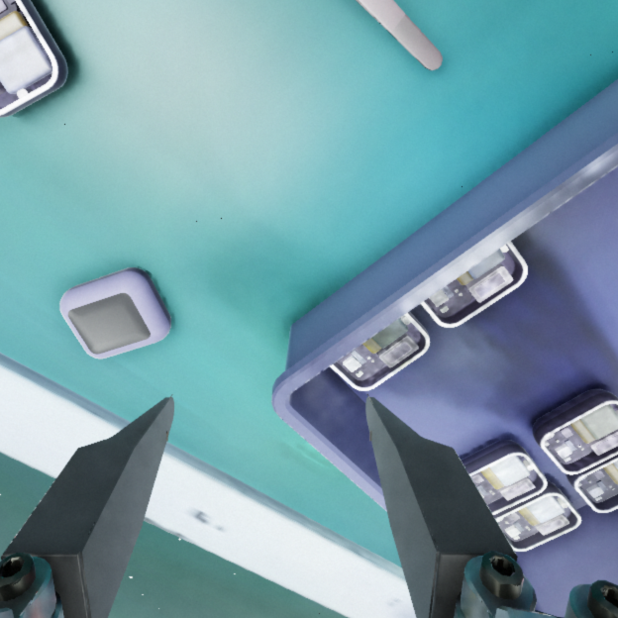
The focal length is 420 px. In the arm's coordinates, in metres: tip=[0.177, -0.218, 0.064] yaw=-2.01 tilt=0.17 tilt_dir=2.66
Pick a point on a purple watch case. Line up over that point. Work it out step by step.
Purple watch case: pixel (117, 300)
Where the gripper would land: (272, 289)
Offset right in the image ≈ -0.069 m
Offset up in the image ≈ 0.001 m
Image right, in the arm's axes = (cos(yaw), sin(yaw)) = (cos(-2.01), sin(-2.01)) = (-0.425, -0.905)
Image up, in the arm's axes = (-sin(yaw), cos(yaw)) = (0.905, -0.425)
Move = offset right * image right + offset up * image up = -0.069 * (-0.425, -0.905) + 0.001 * (0.905, -0.425) = (0.030, 0.062) m
Target = tip + move = (0.177, -0.218) + (0.030, 0.062) = (0.207, -0.156) m
Distance to move = sqrt(0.030^2 + 0.062^2) = 0.069 m
Lined up before the move (within 0.02 m)? 0.069 >= 0.02, so no
